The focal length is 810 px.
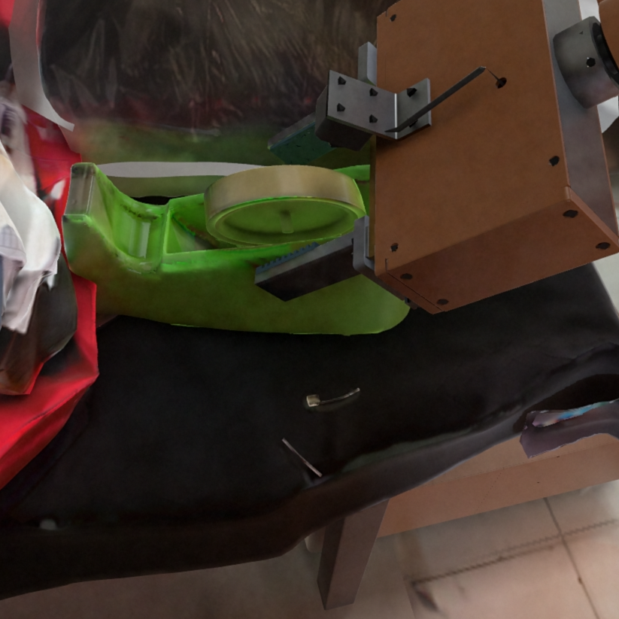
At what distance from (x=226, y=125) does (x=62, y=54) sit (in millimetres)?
104

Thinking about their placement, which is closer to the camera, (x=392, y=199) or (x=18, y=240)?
(x=392, y=199)

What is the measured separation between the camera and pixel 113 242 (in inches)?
17.27

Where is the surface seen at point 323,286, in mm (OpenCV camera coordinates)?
(7, -12, 408)

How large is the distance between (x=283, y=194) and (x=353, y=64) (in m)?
0.128

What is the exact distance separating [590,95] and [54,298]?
0.276m

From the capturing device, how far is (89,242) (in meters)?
0.424

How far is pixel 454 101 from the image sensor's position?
1.140ft

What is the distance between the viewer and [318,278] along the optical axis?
40.2 cm

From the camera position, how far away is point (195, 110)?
47.7 centimetres

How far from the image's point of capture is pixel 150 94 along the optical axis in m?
0.473

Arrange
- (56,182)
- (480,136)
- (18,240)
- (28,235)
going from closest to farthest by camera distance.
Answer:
1. (480,136)
2. (18,240)
3. (28,235)
4. (56,182)

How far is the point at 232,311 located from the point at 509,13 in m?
0.218

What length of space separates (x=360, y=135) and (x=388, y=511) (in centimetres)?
93.2

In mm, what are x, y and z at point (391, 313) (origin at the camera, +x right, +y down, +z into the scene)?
(47, 2, 467)

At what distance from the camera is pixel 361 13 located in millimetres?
491

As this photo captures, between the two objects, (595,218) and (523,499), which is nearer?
(595,218)

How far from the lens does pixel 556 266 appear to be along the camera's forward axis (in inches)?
12.82

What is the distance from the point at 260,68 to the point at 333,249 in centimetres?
15.6

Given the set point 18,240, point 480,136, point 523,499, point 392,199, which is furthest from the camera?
point 523,499

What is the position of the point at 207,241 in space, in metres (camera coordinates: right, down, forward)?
(-0.061, -0.041, 0.487)

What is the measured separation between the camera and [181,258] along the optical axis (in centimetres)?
44.1

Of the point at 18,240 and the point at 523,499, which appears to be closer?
the point at 18,240
